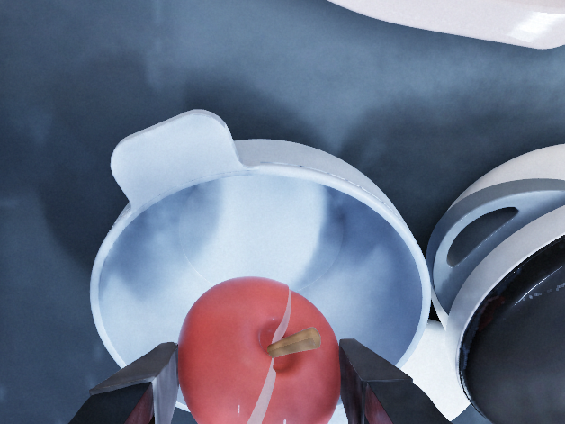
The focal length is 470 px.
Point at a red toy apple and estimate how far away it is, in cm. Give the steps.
Pixel: (285, 378)
Endpoints: (178, 371), (340, 367)
Span in pixels = sqrt((340 - 178)^2 + (371 - 367)^2) = 162 px
Physical span ≈ 4.7 cm
Depth = focal length * physical span / span in pixels = 470 * 4.7 / 162 = 13.6 cm
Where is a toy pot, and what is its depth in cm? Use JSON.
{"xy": [498, 228], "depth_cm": 15.4}
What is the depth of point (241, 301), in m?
0.138
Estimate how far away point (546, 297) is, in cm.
14.2
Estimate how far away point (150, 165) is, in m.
0.138
